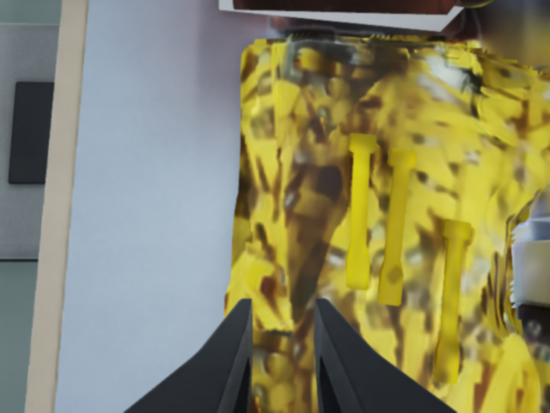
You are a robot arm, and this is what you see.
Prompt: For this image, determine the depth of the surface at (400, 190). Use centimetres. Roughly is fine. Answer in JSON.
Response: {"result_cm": 17}

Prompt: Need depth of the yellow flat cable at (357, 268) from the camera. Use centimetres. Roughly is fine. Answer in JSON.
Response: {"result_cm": 16}

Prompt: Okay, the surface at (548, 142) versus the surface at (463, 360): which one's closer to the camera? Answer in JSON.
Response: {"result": "surface at (463, 360)"}

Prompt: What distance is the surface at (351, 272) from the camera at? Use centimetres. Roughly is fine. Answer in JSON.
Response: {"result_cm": 16}

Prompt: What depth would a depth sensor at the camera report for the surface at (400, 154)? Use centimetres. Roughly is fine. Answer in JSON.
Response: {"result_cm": 17}

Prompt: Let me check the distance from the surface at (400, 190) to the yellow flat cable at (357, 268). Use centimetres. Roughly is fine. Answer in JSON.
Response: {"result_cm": 3}

